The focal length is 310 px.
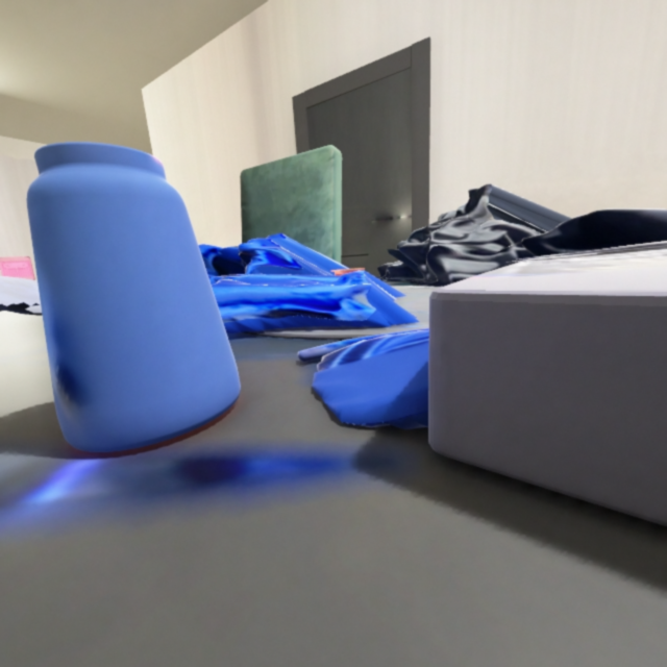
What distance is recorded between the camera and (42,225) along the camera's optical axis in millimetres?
79

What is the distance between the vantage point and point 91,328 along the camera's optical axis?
0.266ft

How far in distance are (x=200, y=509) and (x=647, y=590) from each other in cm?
7.8

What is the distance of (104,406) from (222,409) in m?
0.03

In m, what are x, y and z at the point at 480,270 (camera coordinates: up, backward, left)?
(0.089, -0.429, -0.207)

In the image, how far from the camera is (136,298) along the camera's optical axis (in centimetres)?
8.4

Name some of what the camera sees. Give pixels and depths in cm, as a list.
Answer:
- blue tapered cylinder (105, 214): 8.0 cm

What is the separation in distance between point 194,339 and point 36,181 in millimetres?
55

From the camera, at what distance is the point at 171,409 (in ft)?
0.29

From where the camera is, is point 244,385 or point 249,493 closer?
point 249,493

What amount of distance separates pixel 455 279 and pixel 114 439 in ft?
1.42

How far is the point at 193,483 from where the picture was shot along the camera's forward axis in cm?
7.4

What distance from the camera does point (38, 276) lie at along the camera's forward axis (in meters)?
0.08

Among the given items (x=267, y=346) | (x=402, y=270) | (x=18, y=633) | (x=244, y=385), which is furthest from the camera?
(x=402, y=270)

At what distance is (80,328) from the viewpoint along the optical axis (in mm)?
81

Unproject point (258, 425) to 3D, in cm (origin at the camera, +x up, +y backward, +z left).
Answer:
(-3.0, -9.8, 2.4)

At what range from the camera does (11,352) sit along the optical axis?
0.22m

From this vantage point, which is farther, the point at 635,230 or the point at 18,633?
the point at 635,230
